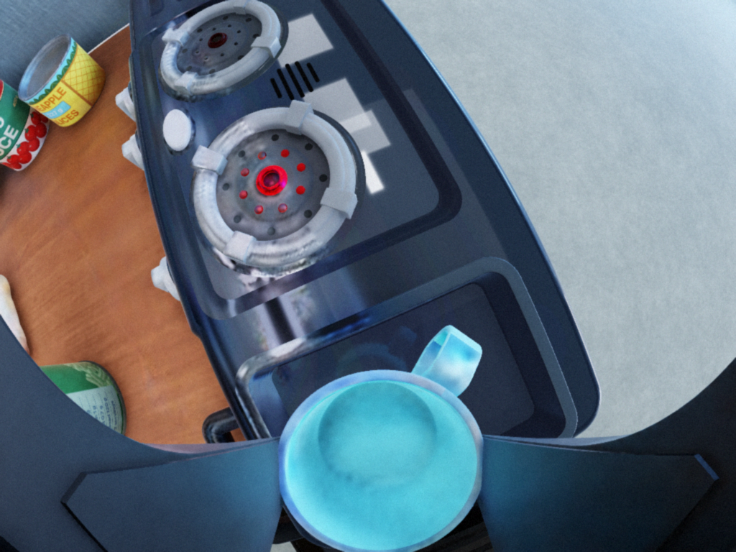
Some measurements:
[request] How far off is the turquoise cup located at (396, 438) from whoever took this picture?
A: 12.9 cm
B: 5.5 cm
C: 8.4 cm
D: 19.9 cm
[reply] A
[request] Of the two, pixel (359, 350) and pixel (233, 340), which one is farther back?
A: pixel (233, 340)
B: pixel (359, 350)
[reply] B
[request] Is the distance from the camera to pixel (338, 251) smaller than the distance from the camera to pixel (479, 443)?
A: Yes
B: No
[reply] B
